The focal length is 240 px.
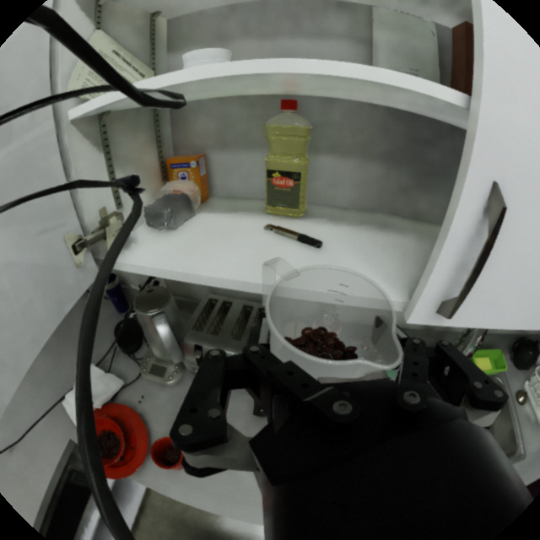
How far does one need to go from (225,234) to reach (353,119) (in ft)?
1.16

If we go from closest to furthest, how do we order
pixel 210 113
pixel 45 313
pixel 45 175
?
pixel 45 175 → pixel 45 313 → pixel 210 113

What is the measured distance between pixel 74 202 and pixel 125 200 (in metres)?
0.11

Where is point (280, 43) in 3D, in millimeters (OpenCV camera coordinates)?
(21, -460, 337)

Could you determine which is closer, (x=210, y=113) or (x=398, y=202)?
(x=210, y=113)

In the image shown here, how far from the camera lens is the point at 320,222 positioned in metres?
0.47

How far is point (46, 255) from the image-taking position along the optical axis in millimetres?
237

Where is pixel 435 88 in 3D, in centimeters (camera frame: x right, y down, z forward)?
(15.7, -17.2, 14.3)

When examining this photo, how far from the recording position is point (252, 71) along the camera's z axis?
0.17 m

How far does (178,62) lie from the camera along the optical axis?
0.38 metres

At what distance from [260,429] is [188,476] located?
251 millimetres

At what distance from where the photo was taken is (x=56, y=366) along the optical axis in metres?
0.65

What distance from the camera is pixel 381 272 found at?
341mm

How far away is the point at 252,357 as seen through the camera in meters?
0.11

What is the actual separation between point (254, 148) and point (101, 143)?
0.32 metres

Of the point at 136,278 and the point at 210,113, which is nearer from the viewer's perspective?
the point at 210,113

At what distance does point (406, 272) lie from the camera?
341 mm

